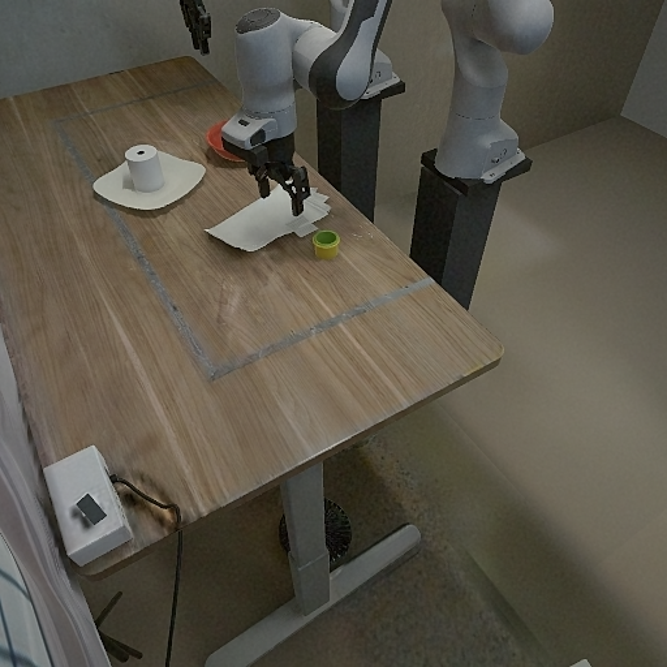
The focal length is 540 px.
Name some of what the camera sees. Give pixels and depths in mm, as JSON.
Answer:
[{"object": "white power strip box", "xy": [94, 507], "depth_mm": 707}, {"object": "white paper roll", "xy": [136, 156], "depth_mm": 1206}, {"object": "white dish", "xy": [181, 183], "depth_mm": 1281}]

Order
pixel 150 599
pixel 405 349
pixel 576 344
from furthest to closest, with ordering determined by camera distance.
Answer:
pixel 576 344 → pixel 150 599 → pixel 405 349

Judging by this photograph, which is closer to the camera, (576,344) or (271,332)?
(271,332)

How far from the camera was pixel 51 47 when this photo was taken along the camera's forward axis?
1.573m

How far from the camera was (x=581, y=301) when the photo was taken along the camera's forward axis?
2.248m

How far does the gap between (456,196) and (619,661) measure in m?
1.245

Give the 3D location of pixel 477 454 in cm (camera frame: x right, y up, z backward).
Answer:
(47.2, -39.5, -178.2)

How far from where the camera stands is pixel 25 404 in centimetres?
87.2

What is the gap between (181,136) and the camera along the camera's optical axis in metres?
1.434

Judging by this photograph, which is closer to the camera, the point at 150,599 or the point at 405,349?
the point at 405,349

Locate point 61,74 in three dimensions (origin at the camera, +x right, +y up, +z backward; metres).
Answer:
(-0.814, 0.775, -1.631)

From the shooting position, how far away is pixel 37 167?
133.5 centimetres

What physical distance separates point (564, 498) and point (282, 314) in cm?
118.7

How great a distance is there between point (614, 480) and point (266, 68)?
5.211ft

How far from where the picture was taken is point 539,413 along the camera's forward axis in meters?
1.885

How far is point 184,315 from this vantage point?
3.284 ft

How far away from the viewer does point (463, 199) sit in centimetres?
127.8

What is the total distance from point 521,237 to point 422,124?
2.287 ft
